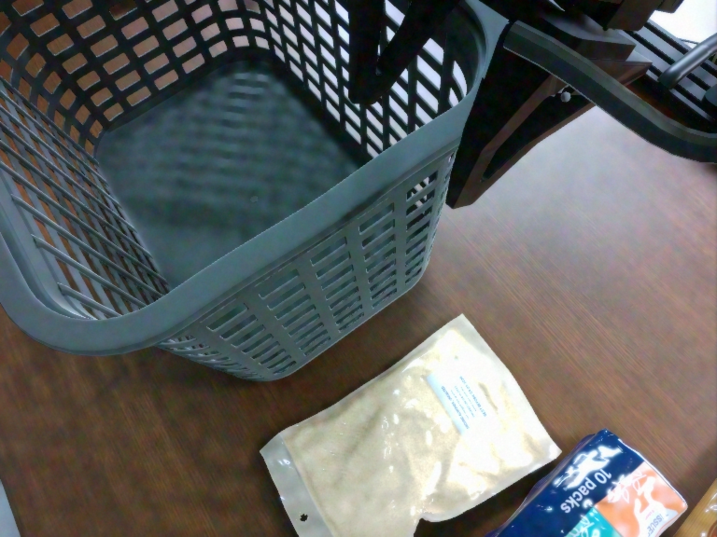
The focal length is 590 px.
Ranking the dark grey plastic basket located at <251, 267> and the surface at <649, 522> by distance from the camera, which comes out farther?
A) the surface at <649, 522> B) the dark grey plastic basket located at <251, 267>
A)
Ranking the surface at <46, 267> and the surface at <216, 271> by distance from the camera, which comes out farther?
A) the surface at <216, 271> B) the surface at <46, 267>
B)
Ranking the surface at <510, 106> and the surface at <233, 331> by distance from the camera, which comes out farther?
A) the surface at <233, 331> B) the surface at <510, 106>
A)
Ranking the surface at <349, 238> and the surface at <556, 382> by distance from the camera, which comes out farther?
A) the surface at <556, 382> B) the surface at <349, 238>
A)
